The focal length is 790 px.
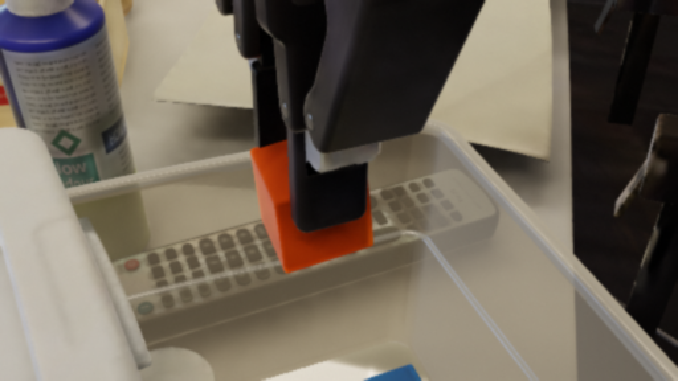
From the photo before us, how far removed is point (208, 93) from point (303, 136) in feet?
0.921

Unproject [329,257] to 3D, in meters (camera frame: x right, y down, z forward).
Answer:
(-0.003, 0.021, 0.245)

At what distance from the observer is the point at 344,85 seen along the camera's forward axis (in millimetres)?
158

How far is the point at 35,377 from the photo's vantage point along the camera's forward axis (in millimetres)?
211

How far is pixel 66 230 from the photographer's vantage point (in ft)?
0.823

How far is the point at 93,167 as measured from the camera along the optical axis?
14.68 inches

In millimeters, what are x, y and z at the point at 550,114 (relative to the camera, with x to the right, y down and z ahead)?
(127, -46, 474)

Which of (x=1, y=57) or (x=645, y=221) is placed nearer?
(x=1, y=57)

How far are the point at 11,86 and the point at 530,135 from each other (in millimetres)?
281

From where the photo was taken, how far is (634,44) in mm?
514

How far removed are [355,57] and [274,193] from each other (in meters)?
0.086

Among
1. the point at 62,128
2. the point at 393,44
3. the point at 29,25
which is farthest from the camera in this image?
the point at 62,128

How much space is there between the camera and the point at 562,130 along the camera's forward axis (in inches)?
20.24

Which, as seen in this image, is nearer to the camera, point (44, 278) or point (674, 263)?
point (44, 278)

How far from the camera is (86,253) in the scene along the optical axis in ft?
0.798

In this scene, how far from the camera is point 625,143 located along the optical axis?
5.918ft

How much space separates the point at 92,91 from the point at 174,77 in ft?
0.461

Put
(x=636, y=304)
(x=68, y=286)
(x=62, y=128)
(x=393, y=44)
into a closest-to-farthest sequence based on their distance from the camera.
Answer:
1. (x=393, y=44)
2. (x=68, y=286)
3. (x=62, y=128)
4. (x=636, y=304)

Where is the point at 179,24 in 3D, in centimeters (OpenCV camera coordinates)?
(-13.0, -13.5, 63.8)

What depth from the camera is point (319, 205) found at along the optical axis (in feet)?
0.735

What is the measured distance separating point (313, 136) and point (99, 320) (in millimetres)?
86

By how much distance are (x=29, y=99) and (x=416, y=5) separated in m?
0.253

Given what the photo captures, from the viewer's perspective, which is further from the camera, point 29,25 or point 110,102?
point 110,102
